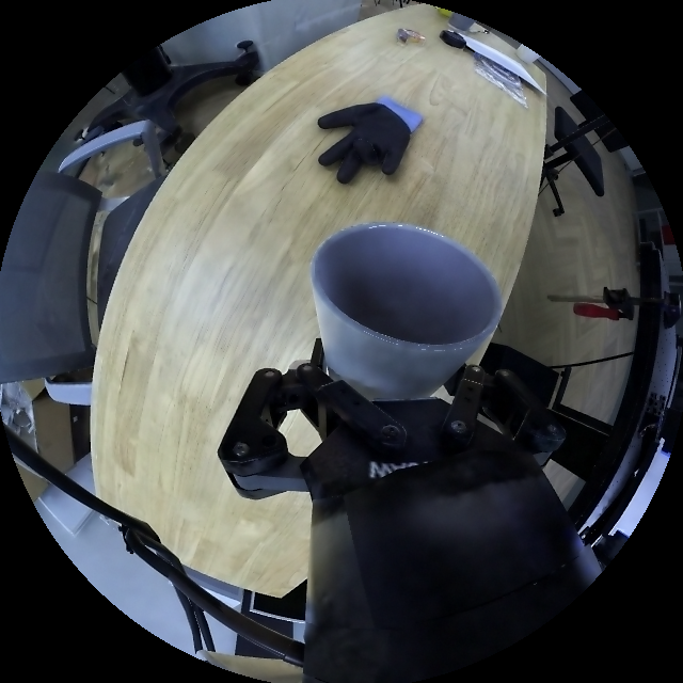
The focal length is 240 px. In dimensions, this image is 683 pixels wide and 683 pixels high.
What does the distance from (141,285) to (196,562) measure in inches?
22.81

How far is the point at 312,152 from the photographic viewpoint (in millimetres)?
235

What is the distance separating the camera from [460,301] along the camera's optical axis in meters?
0.121

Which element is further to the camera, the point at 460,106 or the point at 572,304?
the point at 572,304

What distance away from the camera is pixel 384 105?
22.0 centimetres

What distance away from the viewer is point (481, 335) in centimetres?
7.4

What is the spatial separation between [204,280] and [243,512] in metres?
0.346

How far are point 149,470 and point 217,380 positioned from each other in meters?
0.232

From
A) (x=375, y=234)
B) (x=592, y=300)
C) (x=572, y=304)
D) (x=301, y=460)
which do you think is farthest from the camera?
(x=572, y=304)

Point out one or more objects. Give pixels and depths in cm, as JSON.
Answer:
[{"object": "white mug", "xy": [448, 305], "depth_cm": 13.2}, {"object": "black glove", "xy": [388, 126], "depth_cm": 22.4}]

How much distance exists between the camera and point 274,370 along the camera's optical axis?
0.375 ft

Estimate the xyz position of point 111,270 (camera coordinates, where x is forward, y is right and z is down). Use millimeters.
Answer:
(402, -601, -185)

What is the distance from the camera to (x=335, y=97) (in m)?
0.222

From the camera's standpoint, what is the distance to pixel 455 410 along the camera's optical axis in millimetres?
82

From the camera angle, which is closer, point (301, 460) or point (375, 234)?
point (301, 460)

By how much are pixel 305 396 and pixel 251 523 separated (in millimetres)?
349

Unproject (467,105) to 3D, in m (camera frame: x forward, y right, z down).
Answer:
(0.239, 0.231, -0.432)

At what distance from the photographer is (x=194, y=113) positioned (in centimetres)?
70.3
